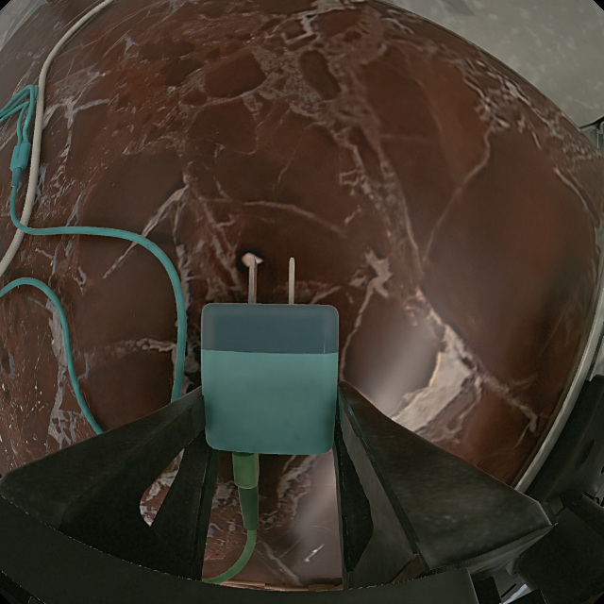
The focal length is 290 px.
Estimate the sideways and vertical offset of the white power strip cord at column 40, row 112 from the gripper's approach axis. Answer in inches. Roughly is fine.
left 7in, then up 6in
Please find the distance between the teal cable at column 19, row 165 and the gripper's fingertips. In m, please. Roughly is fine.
about 0.21m
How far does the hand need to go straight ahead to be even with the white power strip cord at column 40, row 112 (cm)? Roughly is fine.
about 7cm
